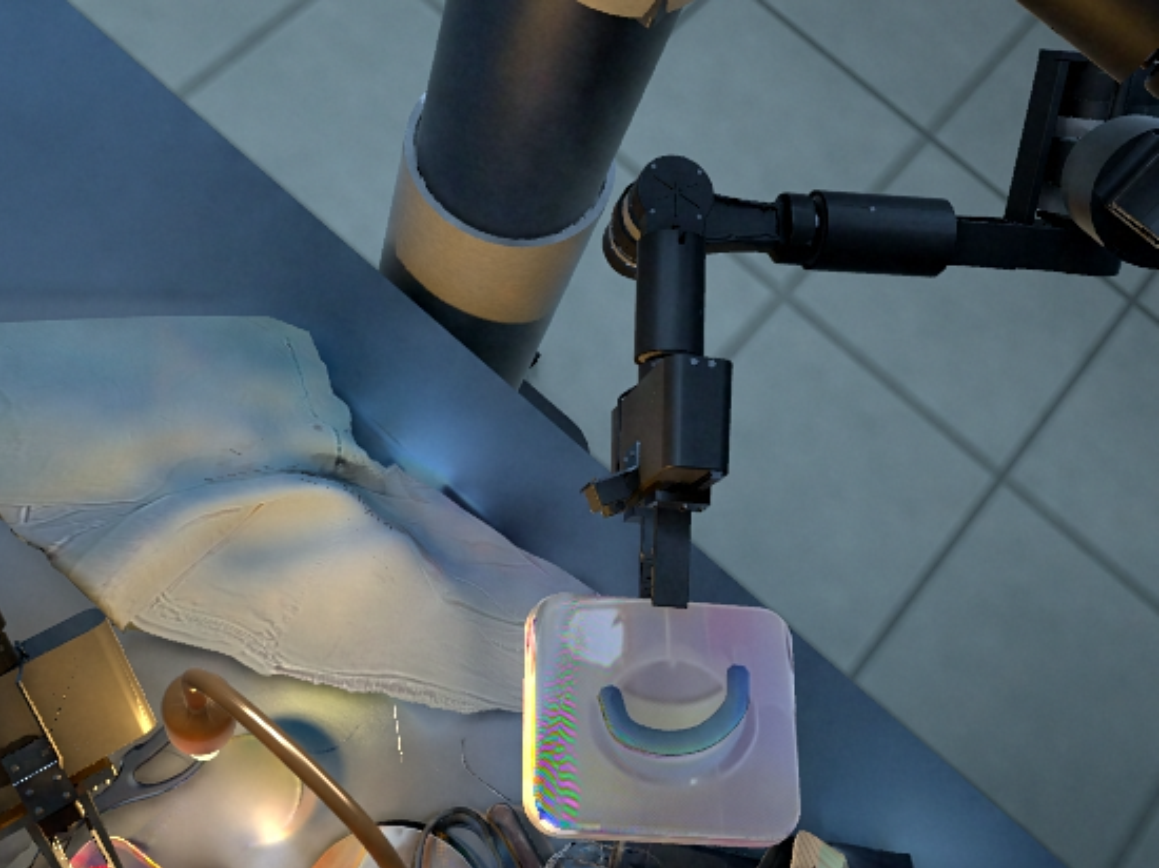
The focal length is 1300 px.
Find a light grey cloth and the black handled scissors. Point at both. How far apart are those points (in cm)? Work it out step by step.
Light grey cloth: at (112, 475), depth: about 100.3 cm
Black handled scissors: at (104, 803), depth: about 93.2 cm
Offset in the image plane: about 23.8 cm
Depth offset = 100.3 - 93.2 = 7.1 cm
Total distance = sqrt(offset in the image plane^2 + depth offset^2) = sqrt(23.8^2 + 7.1^2) = 24.8 cm
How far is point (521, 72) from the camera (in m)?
0.873
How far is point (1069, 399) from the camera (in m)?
2.121
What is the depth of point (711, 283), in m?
2.075
